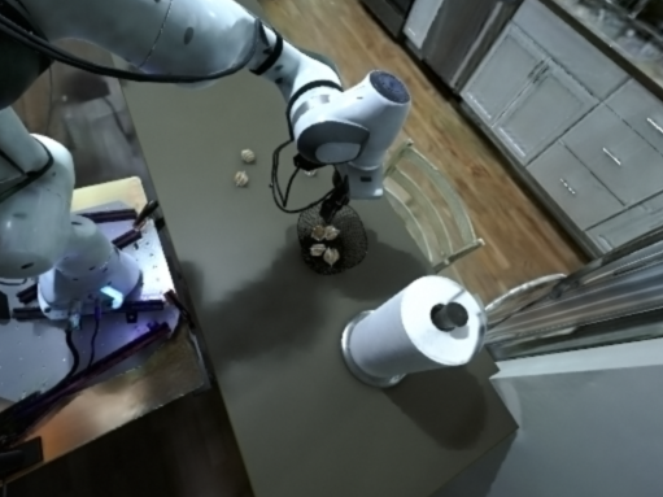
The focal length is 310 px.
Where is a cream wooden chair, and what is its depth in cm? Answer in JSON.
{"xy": [466, 222], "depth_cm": 96.9}
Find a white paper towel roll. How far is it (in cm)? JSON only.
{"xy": [404, 331], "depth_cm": 46.1}
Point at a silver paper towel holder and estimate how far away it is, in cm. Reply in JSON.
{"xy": [349, 360], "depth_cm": 70.8}
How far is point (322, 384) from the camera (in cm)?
68.9
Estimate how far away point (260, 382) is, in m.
0.67
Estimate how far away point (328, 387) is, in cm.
68.8
